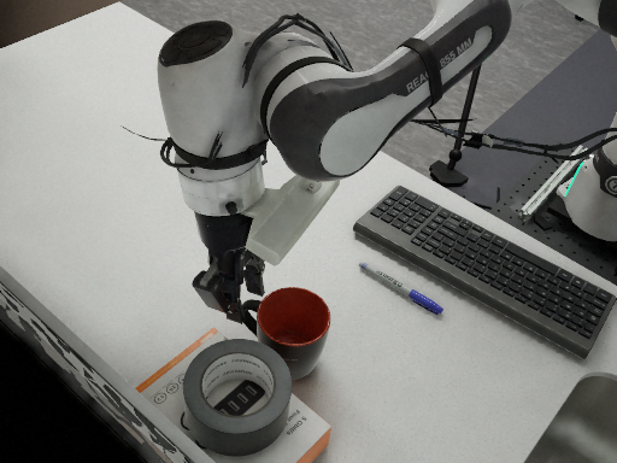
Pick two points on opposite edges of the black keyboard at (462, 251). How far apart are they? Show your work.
True size: about 36.2 cm
Endpoints: (376, 203), (601, 328)
Size in pixels = sqrt((601 - 376)^2 + (328 - 203)^2) = 257 px
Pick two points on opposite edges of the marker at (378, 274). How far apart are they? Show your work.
True size: about 8.4 cm
Endpoints: (359, 263), (409, 292)
Size in pixels = sqrt((409 - 359)^2 + (292 - 263)^2) = 58 px
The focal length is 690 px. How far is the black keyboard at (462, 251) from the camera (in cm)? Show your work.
Depth = focal length * true size / size in pixels = 690 * 36.2 / 257 = 97.2 cm
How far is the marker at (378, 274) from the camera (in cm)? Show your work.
Depth = focal length * true size / size in pixels = 690 * 8.4 / 58 = 99.9 cm
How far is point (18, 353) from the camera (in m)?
1.101
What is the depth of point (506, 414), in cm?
84.8
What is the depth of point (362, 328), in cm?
92.1
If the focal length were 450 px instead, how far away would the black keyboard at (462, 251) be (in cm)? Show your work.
Depth = focal length * true size / size in pixels = 450 * 36.2 / 257 = 63.4 cm
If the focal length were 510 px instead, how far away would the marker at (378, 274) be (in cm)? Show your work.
Depth = focal length * true size / size in pixels = 510 * 8.4 / 58 = 73.9 cm
